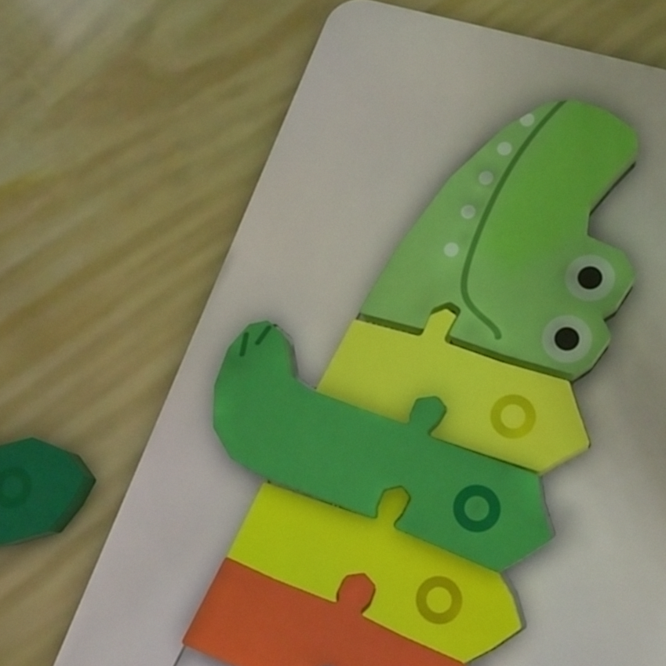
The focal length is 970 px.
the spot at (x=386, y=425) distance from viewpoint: 8.4 inches
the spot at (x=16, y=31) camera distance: 10.8 inches
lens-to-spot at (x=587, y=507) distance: 8.3 inches
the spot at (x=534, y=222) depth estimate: 8.7 inches
